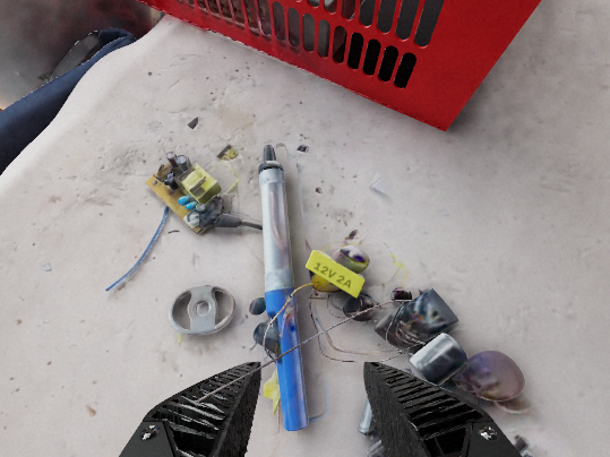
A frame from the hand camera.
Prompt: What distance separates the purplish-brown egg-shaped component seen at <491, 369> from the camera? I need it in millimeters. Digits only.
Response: 170

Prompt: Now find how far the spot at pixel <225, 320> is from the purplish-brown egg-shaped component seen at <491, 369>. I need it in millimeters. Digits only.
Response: 153

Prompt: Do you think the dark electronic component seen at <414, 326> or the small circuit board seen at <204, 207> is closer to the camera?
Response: dark electronic component

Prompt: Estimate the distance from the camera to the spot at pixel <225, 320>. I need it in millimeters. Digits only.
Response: 183

